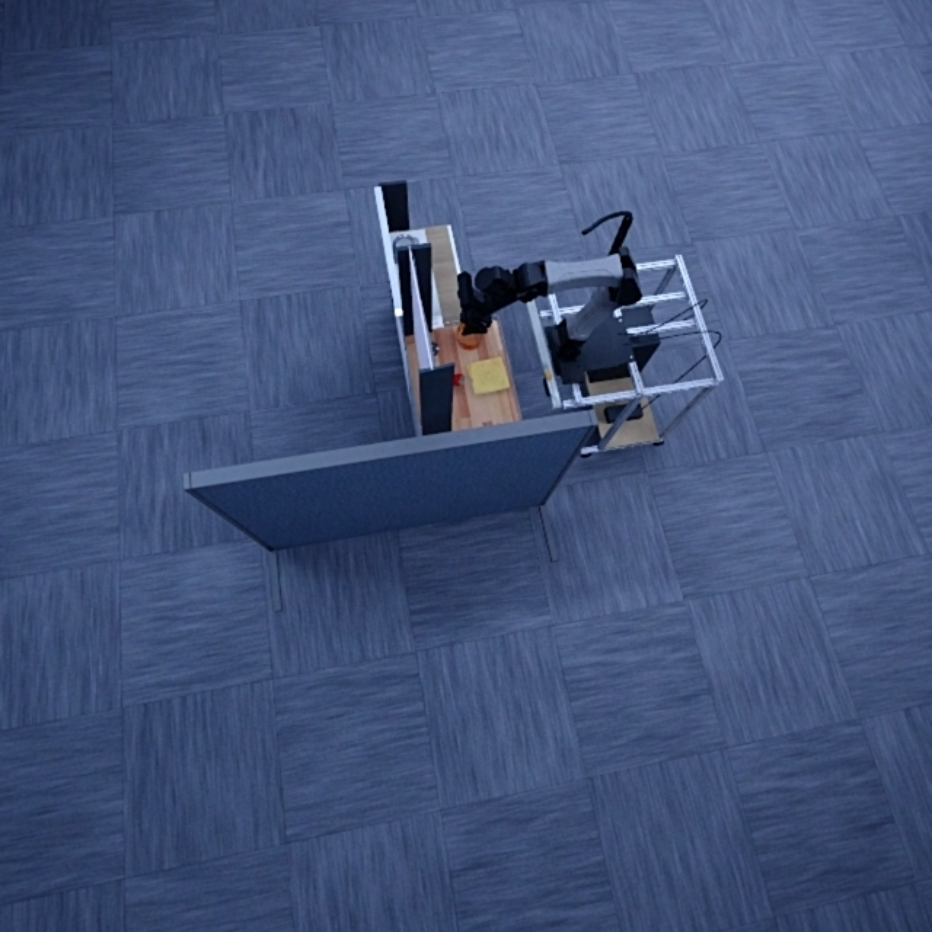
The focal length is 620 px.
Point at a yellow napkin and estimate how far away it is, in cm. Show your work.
Pixel: (494, 376)
Opposite edges: (470, 380), (505, 371)
Apparent size = sqrt((505 - 470)^2 + (380 - 371)^2) = 36 px
Actual size ≈ 10.9 cm
Depth = focal length * actual size / apparent size = 620 * 10.9 / 36 = 187.7 cm
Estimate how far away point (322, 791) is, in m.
2.041
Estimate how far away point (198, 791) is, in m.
2.024
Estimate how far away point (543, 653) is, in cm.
221.0
